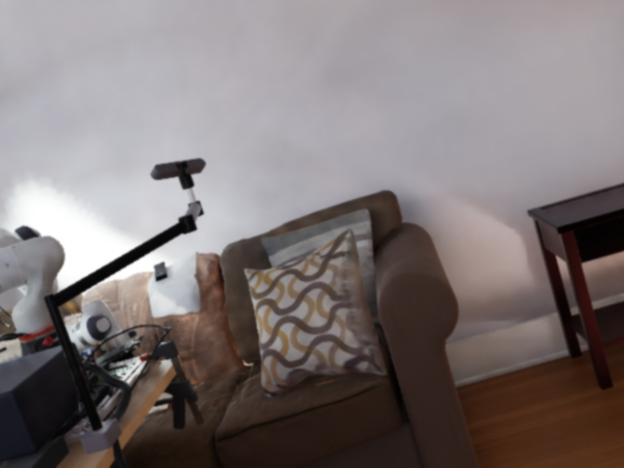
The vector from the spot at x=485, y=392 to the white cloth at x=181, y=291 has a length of 1.25 m.
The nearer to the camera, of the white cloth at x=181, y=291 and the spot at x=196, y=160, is the spot at x=196, y=160.
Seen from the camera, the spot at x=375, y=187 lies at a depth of 3.21 m.
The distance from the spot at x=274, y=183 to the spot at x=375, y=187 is 0.40 m.
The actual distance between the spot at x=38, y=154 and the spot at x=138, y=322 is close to 0.83 m.
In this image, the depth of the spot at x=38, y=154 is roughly 3.21 m.
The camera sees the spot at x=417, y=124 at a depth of 3.16 m.
